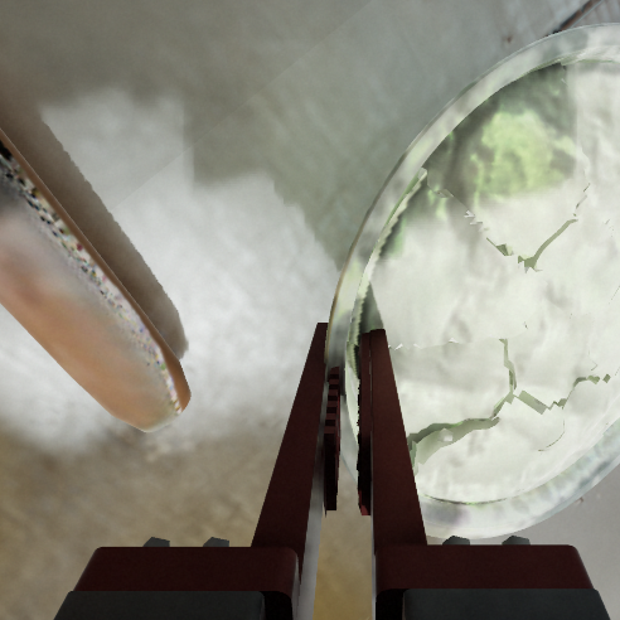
the depth at the surface at x=497, y=426, in centimetres? A rough figure will do. Reply in plain English. From the viewpoint of this photo, the surface at x=497, y=426 is 15 centimeters away.
What's the range from the camera to the surface at x=609, y=112, in centimetres? A rough figure will do. Reply in plain English. The distance from the camera to the surface at x=609, y=112 is 13 centimeters.
What's the camera's distance to the surface at x=618, y=397, in centimetres? A rough figure will do. Reply in plain English. The camera is separated from the surface at x=618, y=397 by 17 centimeters.
does the camera sit more than 4 centimeters from the surface at x=204, y=563 Yes.
